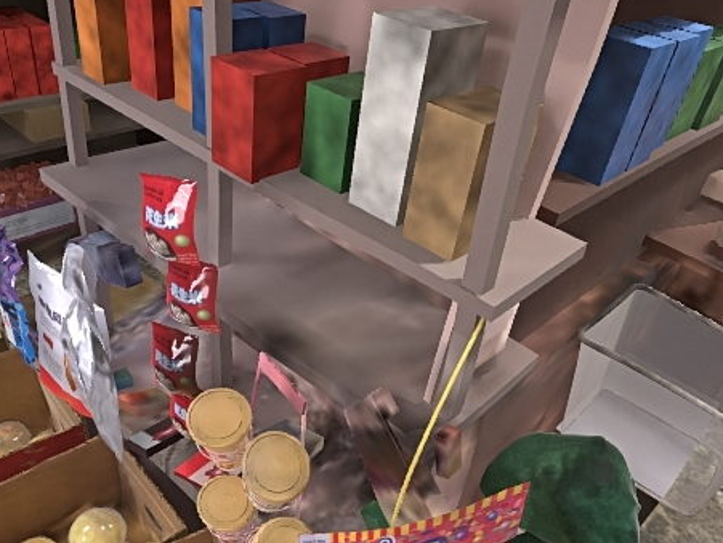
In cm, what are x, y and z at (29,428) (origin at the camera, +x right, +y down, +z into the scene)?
(-77.7, 36.7, 142.6)

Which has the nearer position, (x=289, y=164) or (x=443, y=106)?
(x=443, y=106)

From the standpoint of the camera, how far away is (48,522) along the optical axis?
3.881ft

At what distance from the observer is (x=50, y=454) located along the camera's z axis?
1.170 meters

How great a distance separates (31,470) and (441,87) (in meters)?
0.950

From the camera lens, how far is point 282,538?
0.789 m

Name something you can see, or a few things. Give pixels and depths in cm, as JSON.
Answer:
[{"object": "lumpy green bag", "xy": [587, 502], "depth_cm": 116.2}]

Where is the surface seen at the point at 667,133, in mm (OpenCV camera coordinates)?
(512, -229, 1094)

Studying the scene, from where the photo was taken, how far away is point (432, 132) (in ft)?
2.171

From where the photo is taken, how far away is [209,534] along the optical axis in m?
1.053

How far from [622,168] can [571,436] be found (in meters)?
0.595

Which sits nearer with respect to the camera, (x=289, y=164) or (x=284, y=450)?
(x=284, y=450)

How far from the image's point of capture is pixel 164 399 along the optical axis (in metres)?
1.195

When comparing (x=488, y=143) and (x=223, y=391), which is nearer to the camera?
(x=488, y=143)

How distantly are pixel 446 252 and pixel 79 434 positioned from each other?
883 mm

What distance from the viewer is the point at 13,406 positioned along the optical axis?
1.382 metres

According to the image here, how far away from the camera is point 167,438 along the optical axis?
1.126 metres

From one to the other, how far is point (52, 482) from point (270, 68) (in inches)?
34.25
